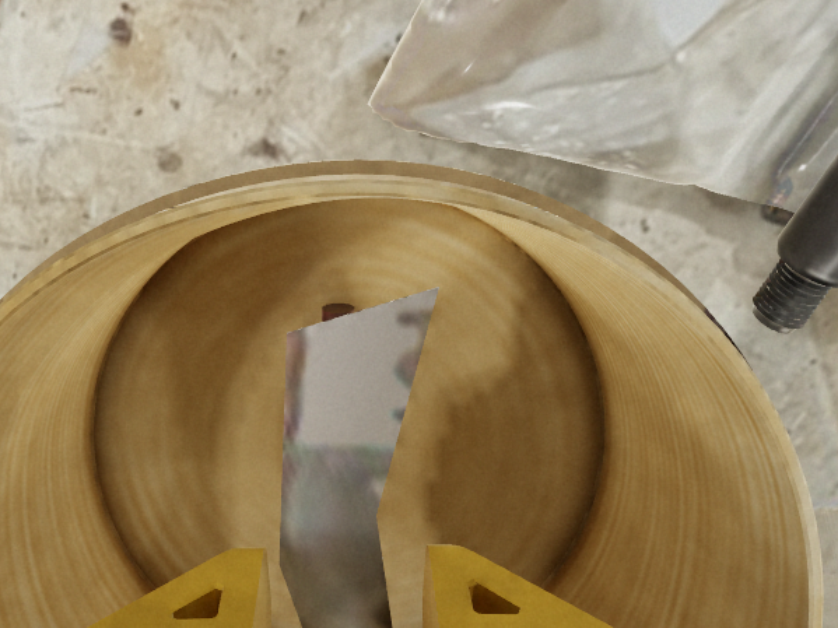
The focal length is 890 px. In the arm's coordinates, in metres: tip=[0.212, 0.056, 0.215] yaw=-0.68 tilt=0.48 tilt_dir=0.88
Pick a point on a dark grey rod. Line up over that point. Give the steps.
Dark grey rod: at (823, 252)
Spot straight below the gripper: (344, 339)
Offset right in the picture ≈ 0.096 m
Offset up in the picture ≈ 0.026 m
Picture right, in the arm's axes = (cos(yaw), sin(yaw)) = (cos(-0.68), sin(-0.68)) = (0.778, -0.629)
Picture up, in the arm's axes = (-sin(yaw), cos(yaw)) = (0.629, 0.778)
Move = offset right * picture right + offset up * picture up = 0.096 * (0.778, -0.629) + 0.026 * (0.629, 0.778) = (0.091, -0.040) m
New position = tip + move = (0.212, 0.056) + (0.091, -0.040) = (0.303, 0.016) m
Distance to move = sqrt(0.091^2 + (-0.040)^2) = 0.099 m
Lined up to begin with (within 0.02 m)? 0.099 >= 0.02, so no
